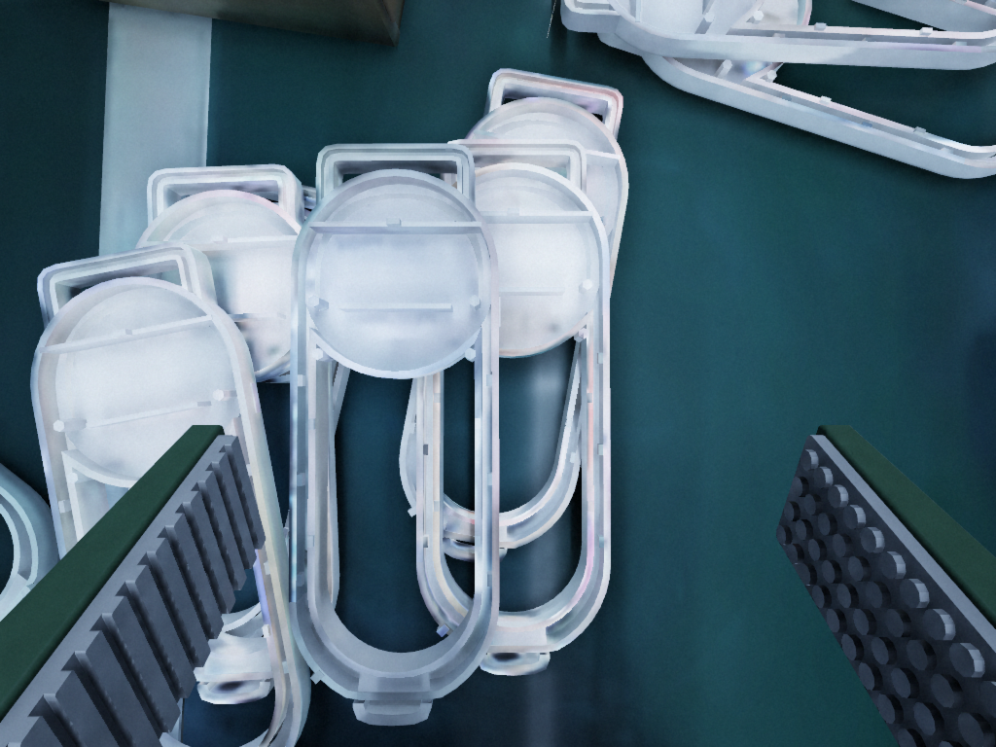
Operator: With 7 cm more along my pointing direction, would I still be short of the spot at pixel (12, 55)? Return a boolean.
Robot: True
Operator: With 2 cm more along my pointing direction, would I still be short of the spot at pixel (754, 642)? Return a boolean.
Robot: True
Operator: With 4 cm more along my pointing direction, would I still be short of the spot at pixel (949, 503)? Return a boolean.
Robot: True
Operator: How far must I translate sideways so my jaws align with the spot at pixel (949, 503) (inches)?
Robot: Right: 6.5 in.
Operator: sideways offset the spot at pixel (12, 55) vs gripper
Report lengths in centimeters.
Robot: Left: 19.5 cm.
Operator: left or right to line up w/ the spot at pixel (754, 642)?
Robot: Right.
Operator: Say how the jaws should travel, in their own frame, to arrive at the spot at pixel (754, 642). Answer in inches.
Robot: Right: 3.6 in / down: 5.0 in / forward: 1.9 in.
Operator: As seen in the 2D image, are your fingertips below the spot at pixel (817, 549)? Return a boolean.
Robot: False.
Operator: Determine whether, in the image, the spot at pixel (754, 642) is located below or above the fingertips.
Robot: Below.
